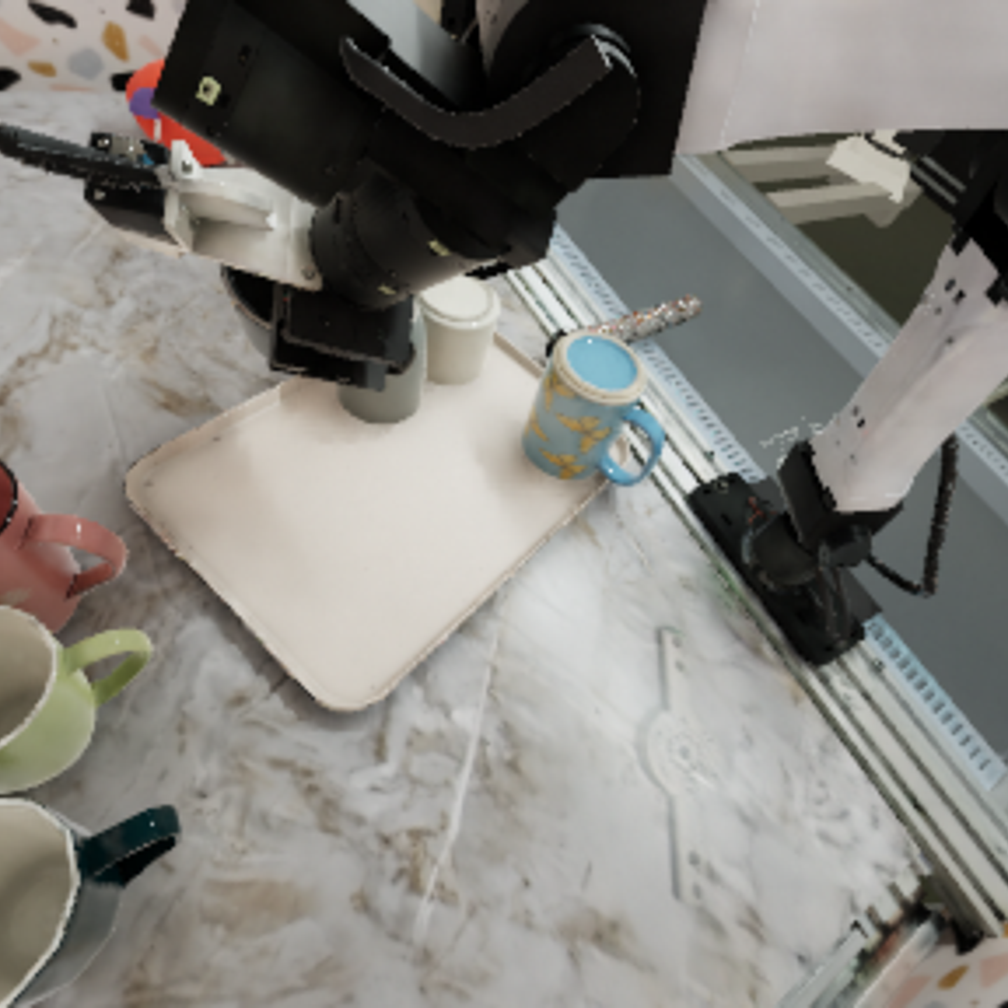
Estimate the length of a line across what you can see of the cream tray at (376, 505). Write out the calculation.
Real span ≈ 26.9 cm
Opposite edges: (283, 381), (487, 597)
Span in the image = √((487 - 283)² + (597 - 381)²) = 297 px
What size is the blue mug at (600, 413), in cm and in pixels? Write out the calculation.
Real span ≈ 13.1 cm
Opposite edges: (579, 479), (624, 343)
Span in the image = √((624 - 579)² + (479 - 343)²) = 143 px
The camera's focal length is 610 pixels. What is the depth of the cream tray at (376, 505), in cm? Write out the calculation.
Distance from the camera = focal length × real span / span in the image = 610 × 26.9 / 297 = 55.2 cm
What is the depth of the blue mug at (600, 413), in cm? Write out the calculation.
Distance from the camera = focal length × real span / span in the image = 610 × 13.1 / 143 = 55.9 cm
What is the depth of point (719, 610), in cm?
55.6
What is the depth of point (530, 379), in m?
0.65
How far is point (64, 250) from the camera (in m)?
0.59
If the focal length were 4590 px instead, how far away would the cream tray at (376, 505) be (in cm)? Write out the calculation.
Distance from the camera = focal length × real span / span in the image = 4590 × 26.9 / 297 = 415.7 cm
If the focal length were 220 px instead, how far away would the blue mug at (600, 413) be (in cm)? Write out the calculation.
Distance from the camera = focal length × real span / span in the image = 220 × 13.1 / 143 = 20.2 cm
